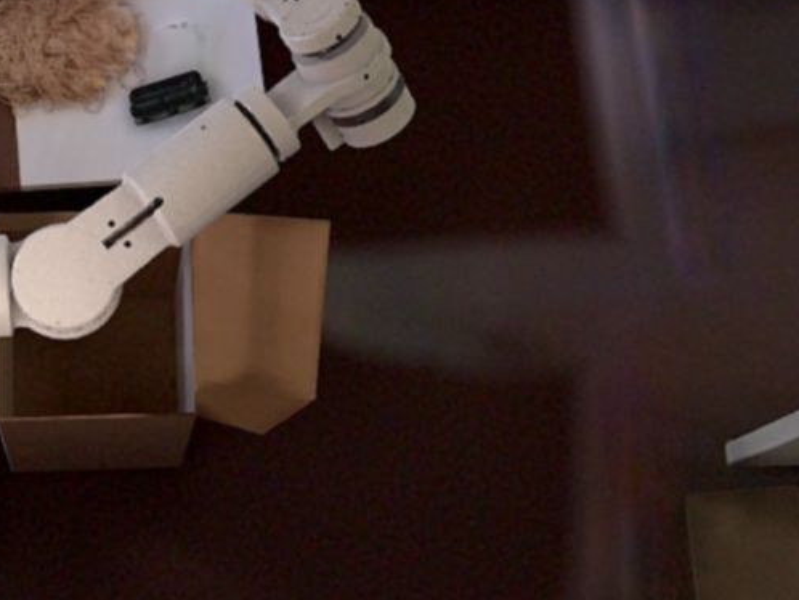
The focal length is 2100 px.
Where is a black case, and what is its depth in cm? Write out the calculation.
Position in the image: (154, 108)
Opposite edges: (130, 110), (208, 86)
Apparent size = √((208 − 130)² + (110 − 86)²) = 82 px
True size ≈ 11.2 cm
Depth = focal length × true size / apparent size = 2100 × 11.2 / 82 = 286.8 cm
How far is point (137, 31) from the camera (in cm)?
291.6
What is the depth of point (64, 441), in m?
3.036
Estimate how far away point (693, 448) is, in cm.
348.6
